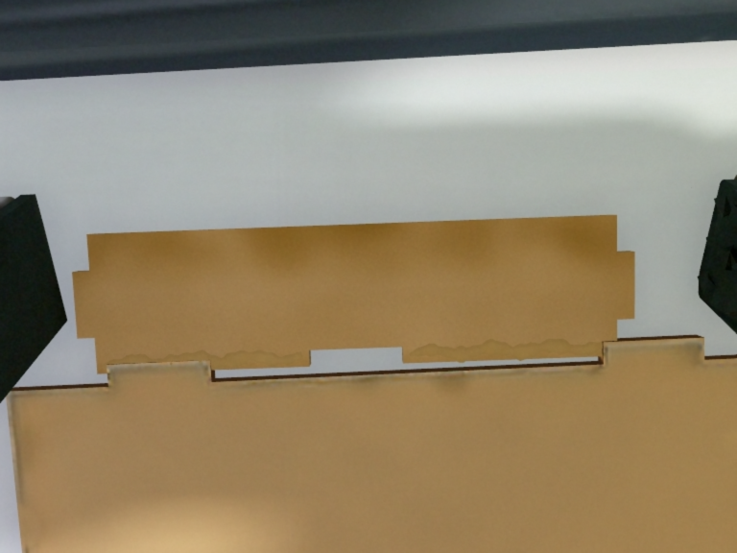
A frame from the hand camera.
### How far should the end effector advance along its axis to be level with point (85, 176)?
0.3 inches

### In 3D, how far are the fingertips from point (563, 183)?
1.2 inches

### what correction lines the end effector up with point (154, 68)? horizontal and vertical
A) 1.3 inches to the left, 0.9 inches up
B) 1.3 inches to the left, 0.9 inches down
C) 1.3 inches to the right, 0.9 inches down
D) 1.3 inches to the right, 0.9 inches up
A) 1.3 inches to the left, 0.9 inches up

### Compared with the jaws, is point (85, 176) on the left or the right?
A) left
B) right
A) left

### From the tips of the fingers, how far forward along the approach axis is point (154, 68)?
0.4 inches

